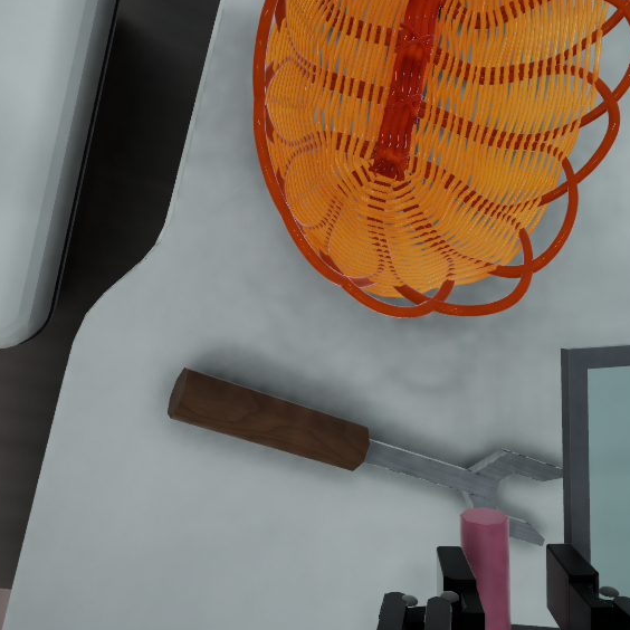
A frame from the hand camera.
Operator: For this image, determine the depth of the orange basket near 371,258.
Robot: 21.9 cm.
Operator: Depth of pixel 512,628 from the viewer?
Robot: 19.2 cm.
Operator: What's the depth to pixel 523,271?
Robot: 20.8 cm.
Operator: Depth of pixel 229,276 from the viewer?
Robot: 22.3 cm.
